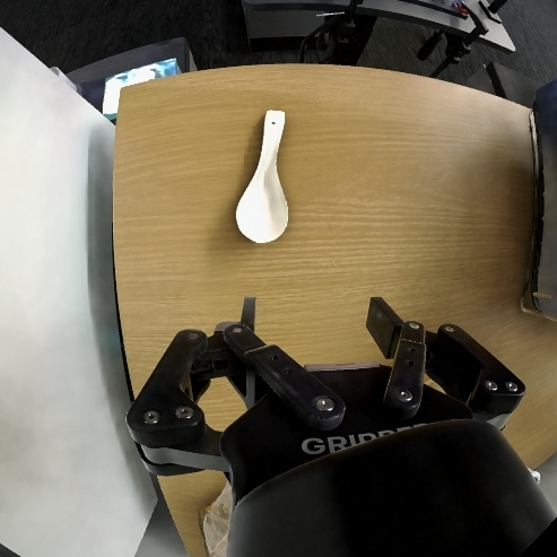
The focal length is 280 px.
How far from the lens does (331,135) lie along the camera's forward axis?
25.0 centimetres

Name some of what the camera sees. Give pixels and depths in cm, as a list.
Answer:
- dish rack (551, 264): 20.0 cm
- white spoon (267, 224): 24.6 cm

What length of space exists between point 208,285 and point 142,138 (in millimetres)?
169

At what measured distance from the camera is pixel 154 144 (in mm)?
238

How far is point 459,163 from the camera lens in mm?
262

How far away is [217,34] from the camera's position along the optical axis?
2.946 ft

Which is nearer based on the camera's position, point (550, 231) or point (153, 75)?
point (550, 231)

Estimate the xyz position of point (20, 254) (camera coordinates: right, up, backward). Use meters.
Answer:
(-0.234, 0.016, -0.175)

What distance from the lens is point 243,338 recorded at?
11.3 centimetres

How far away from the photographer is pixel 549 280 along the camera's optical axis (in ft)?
0.662

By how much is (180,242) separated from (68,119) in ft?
0.707

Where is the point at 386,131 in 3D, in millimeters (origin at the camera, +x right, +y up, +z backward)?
(120, 153, -253)

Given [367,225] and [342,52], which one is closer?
[367,225]

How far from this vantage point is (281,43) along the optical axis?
87.6 cm

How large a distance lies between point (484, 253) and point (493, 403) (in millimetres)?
274

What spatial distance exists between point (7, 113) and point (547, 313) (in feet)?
1.933

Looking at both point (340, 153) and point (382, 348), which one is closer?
point (382, 348)

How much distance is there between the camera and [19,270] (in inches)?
6.85
